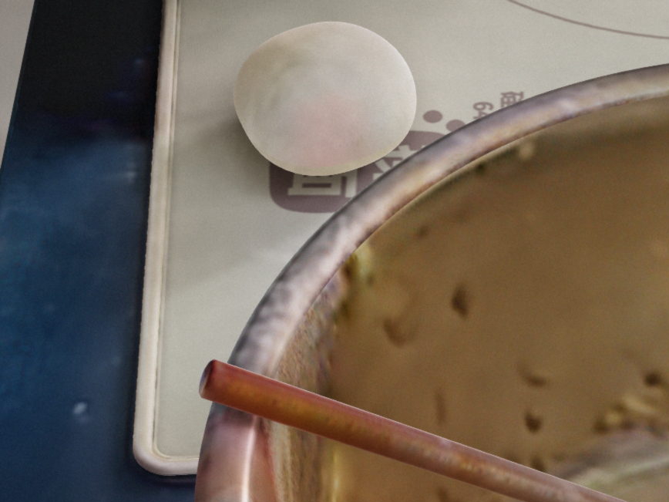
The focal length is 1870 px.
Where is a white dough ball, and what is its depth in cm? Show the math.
Pixel: (359, 103)
Endpoints: (242, 126), (409, 70)
Size in pixels = √((409 - 242)² + (126 - 70)²) = 176 px
Physical size ≈ 5.9 cm
Distance from the camera = focal length × physical size / size in pixels = 1870 × 5.9 / 176 = 62.7 cm
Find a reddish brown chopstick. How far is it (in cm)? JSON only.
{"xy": [302, 404], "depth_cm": 40.5}
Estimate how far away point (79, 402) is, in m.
0.564
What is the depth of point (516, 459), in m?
0.521
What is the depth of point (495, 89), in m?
0.656
